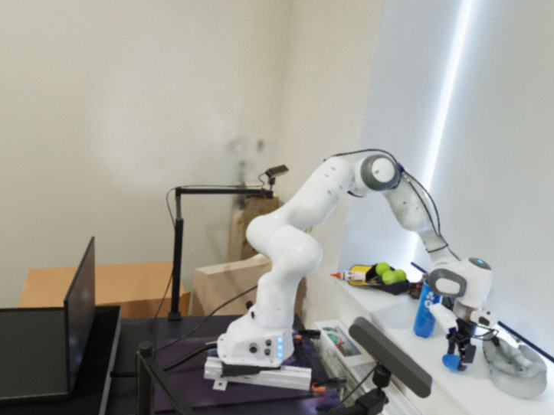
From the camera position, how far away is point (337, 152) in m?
1.911

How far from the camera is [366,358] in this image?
5.346ft

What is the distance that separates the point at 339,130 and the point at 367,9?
0.486 m

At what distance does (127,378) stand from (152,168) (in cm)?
137.0

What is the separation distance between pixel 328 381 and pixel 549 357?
0.773 meters

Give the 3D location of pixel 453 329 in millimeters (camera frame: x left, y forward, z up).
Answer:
(-508, 1206, -352)

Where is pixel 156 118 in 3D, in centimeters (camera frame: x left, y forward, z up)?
(61.0, 232.2, 45.8)

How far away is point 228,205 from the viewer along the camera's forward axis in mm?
2610

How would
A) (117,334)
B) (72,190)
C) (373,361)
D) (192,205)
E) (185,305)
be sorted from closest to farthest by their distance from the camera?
(117,334) → (373,361) → (185,305) → (72,190) → (192,205)

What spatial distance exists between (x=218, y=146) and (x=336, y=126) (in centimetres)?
80.9

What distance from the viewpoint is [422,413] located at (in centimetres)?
137.6

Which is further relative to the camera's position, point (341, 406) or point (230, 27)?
point (230, 27)

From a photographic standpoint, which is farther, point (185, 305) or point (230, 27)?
point (230, 27)

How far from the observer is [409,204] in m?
1.240

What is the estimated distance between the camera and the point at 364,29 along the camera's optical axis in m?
1.710

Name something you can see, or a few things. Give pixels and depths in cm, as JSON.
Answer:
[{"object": "laptop", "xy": [20, 351], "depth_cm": 113.5}]

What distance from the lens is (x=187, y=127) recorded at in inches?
94.02

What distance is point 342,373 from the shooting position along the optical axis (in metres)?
1.623
